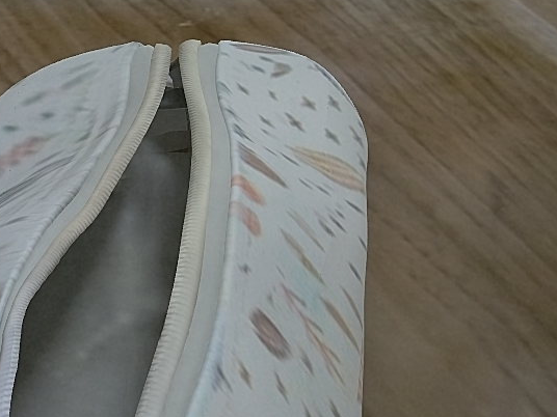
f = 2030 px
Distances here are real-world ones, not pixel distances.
Prompt: Can you estimate how far point (x=485, y=1) is from point (x=514, y=293)?
Response: Looks like 13.3 cm.

Prompt: Can you estimate how far point (x=451, y=193) is from point (x=405, y=45)?
Response: Looks like 7.2 cm.

Prompt: Can you estimate how far point (x=476, y=303) is from point (x=1, y=111)?
Response: Looks like 10.8 cm.

Prompt: Depth estimate for point (x=476, y=303), please.
Response: It's 39.1 cm away.

Prompt: which is nearer, point (x=283, y=245) or point (x=1, y=111)
Response: The nearer one is point (x=283, y=245).

Prompt: How far away from the viewer does point (x=514, y=293) sit?
Response: 39.4 cm from the camera.

Prompt: What distance is point (x=405, y=45) from the camera at?
Response: Roughly 48.9 cm from the viewpoint.

Prompt: Of the two, point (x=451, y=193) and point (x=485, y=1), which one is farther back?
Response: That would be point (x=485, y=1).

